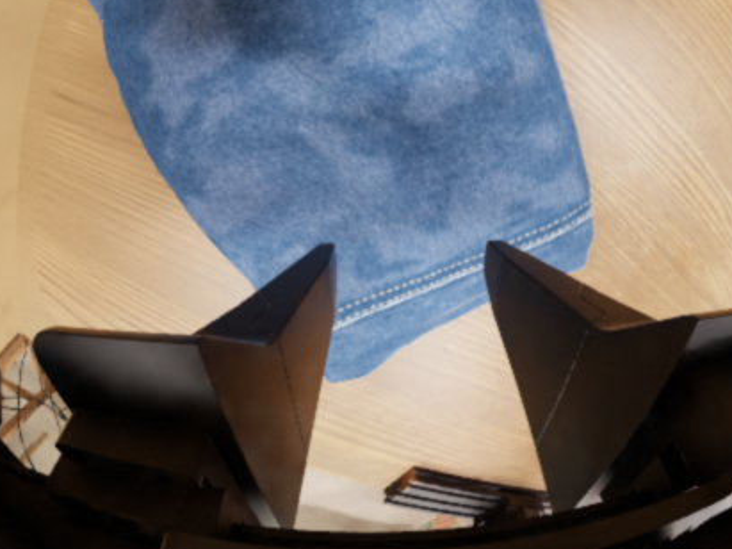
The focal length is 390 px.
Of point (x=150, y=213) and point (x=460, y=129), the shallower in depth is point (x=460, y=129).
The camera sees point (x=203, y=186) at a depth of 15.5 cm.
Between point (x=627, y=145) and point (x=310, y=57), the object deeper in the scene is point (x=627, y=145).
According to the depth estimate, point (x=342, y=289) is 18.4 cm from the camera.
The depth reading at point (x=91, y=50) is 16.5 cm.
